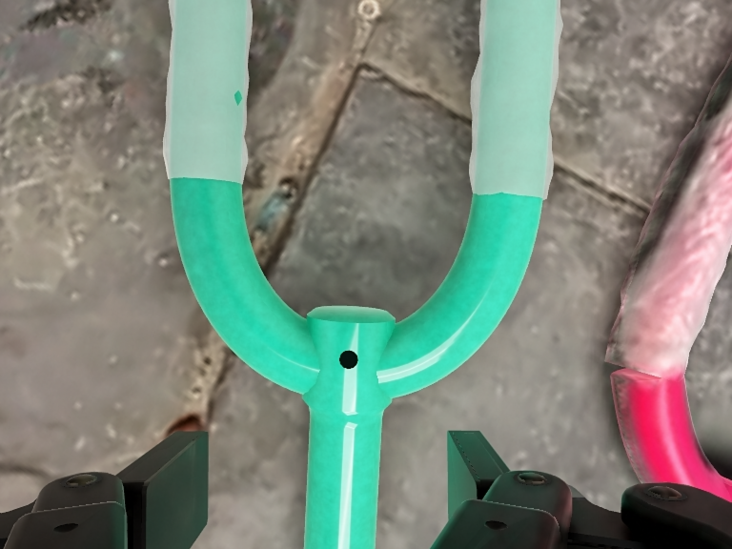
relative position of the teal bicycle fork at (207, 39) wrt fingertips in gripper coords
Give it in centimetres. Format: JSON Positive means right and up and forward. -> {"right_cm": -4.1, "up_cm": 12.2, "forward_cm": 3.4}
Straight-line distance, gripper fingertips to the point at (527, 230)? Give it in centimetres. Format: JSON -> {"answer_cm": 9.9}
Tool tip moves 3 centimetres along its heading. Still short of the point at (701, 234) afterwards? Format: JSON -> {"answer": true}
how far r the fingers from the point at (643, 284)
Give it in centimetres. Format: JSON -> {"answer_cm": 13.7}
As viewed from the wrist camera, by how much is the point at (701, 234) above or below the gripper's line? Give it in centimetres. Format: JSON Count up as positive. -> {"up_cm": 6.3}
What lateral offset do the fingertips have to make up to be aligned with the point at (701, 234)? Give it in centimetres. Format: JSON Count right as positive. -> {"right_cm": 12.7}
